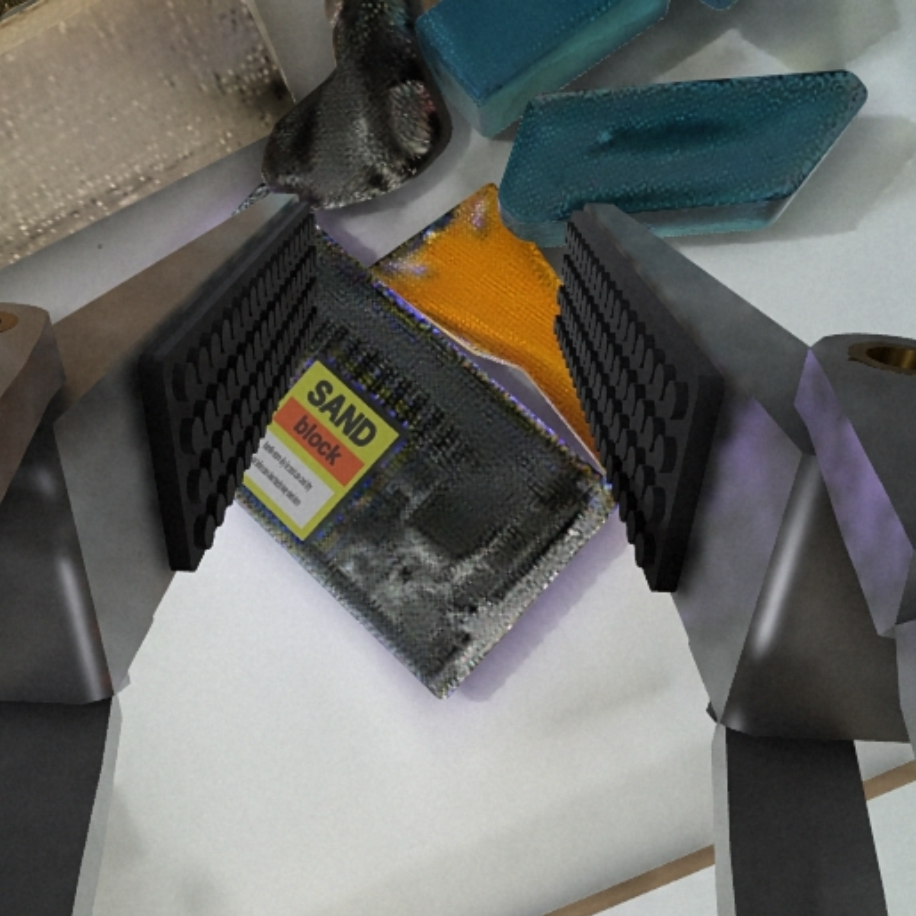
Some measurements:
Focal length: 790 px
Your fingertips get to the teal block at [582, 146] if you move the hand 4.2 cm to the right, 0.5 cm up and 13.9 cm forward.
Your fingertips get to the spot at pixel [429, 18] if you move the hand 0.6 cm to the left, 3.9 cm up and 16.8 cm forward.
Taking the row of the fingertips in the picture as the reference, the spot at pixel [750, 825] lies below it.
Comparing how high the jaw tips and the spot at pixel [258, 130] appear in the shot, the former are lower.
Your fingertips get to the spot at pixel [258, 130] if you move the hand 6.7 cm to the left, 0.6 cm up and 18.2 cm forward.
